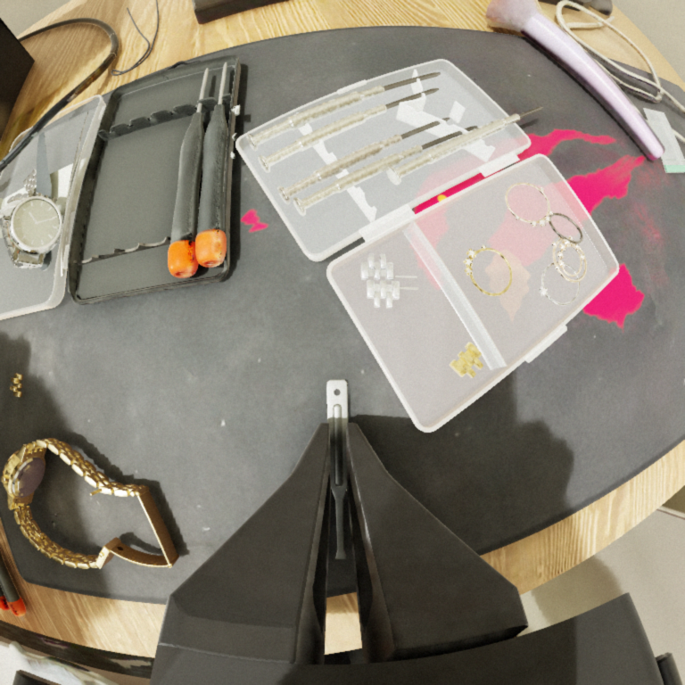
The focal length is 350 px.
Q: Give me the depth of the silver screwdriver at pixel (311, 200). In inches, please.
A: 4.4 inches
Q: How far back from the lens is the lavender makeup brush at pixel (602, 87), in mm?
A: 127 millimeters
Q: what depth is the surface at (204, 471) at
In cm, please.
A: 11.0 centimeters
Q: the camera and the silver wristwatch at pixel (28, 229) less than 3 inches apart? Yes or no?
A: no
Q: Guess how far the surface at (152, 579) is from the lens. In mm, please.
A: 103 millimeters
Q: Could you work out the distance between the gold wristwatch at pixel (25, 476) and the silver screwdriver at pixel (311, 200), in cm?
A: 15.8 centimeters
